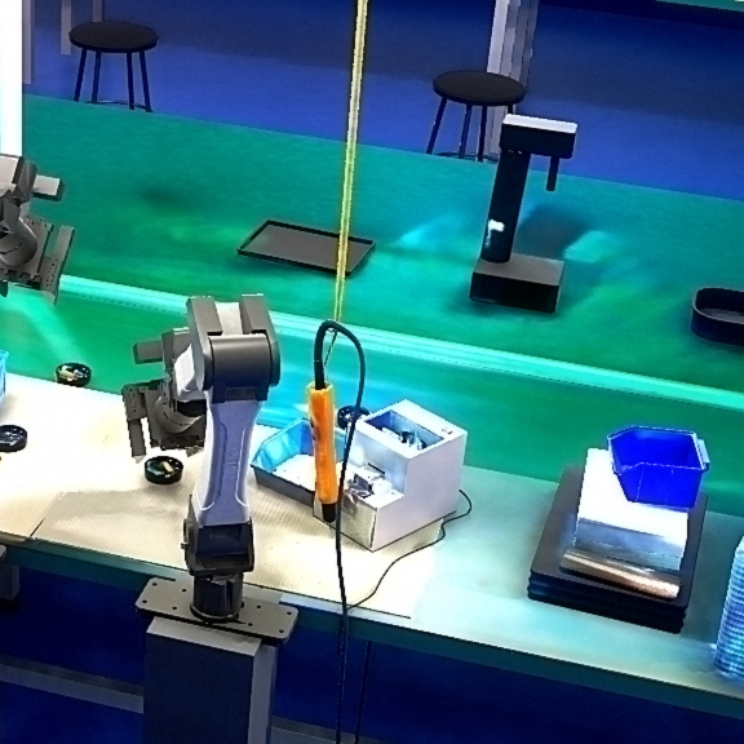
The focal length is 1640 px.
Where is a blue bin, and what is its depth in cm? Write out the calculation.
Location: (651, 472)
Opposite edges: (611, 461), (704, 471)
Size in the image = √((704 − 611)² + (471 − 461)²) = 94 px
Real size ≈ 12.3 cm
Distance = focal length × real size / size in the image = 1640 × 12.3 / 94 = 214.6 cm
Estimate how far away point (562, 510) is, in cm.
228.2
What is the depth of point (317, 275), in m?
3.048
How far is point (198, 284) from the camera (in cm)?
298.1
